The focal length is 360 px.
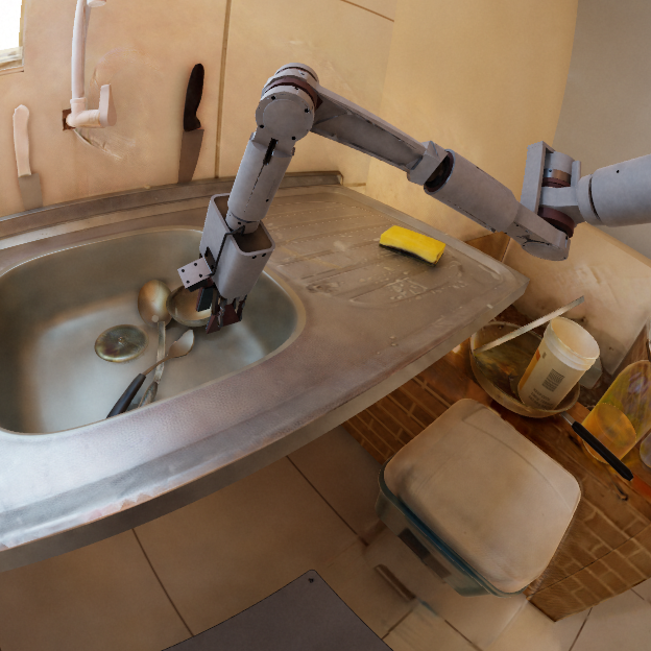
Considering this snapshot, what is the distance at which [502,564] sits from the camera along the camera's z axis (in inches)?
20.72

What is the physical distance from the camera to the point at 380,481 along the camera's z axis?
28.96 inches

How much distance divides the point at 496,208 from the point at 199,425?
1.116ft

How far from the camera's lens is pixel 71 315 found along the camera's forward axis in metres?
0.467

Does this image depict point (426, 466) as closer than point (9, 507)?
No

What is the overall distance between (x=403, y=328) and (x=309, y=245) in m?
0.219

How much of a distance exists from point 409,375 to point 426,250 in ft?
0.860

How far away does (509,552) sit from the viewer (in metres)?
0.529

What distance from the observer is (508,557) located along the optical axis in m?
0.524

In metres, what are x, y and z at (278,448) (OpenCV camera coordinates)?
(-0.035, 0.093, 0.259)

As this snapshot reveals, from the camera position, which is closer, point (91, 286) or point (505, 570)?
point (91, 286)

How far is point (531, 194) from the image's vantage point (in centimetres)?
36.2

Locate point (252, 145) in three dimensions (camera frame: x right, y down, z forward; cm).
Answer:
(-5.7, -14.4, 25.7)

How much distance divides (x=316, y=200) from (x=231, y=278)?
1.504 feet

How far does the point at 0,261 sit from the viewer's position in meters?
0.369

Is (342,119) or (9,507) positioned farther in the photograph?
(342,119)

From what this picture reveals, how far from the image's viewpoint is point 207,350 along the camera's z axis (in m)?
0.494
